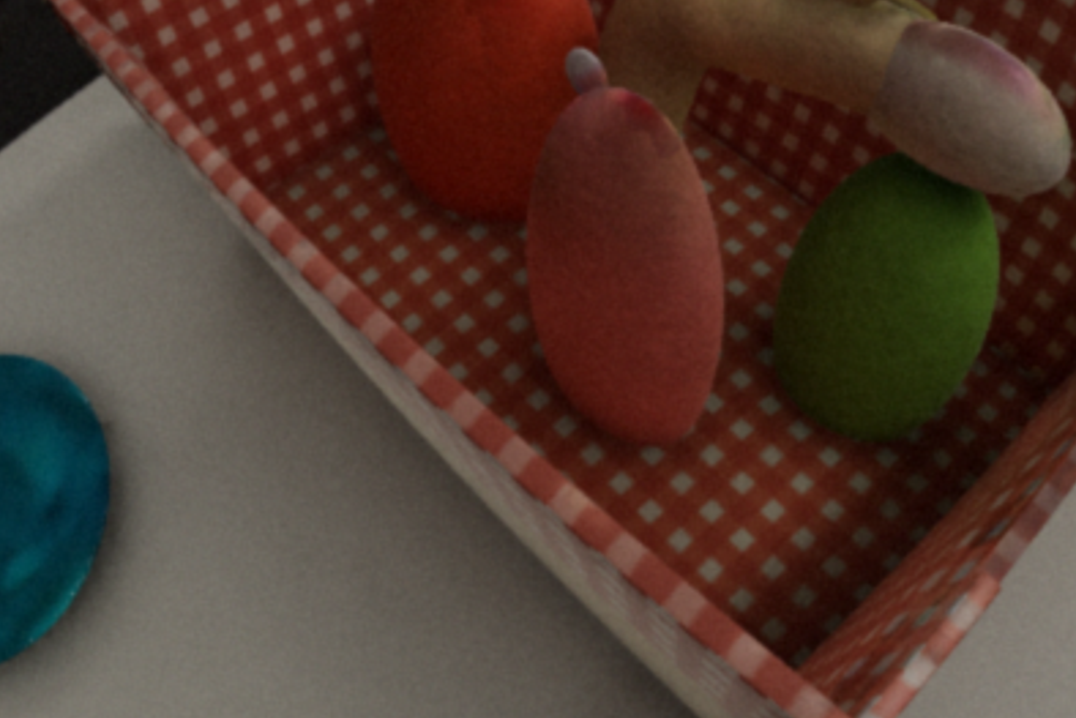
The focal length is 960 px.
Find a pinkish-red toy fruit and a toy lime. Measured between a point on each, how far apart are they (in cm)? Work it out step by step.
Pinkish-red toy fruit: pixel (629, 353), depth ≈ 19.7 cm
Toy lime: pixel (916, 307), depth ≈ 19.2 cm
Difference in the image plane ≈ 6.0 cm
Depth difference = 19.7 - 19.2 = 0.5 cm
Total distance = √(difference in the image plane² + depth difference²) = √(6.0² + 0.5²) = 6.0 cm
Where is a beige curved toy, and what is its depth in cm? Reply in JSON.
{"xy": [998, 126], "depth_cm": 15.7}
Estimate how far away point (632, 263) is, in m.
0.175
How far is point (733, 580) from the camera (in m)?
0.219
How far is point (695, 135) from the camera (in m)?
0.302
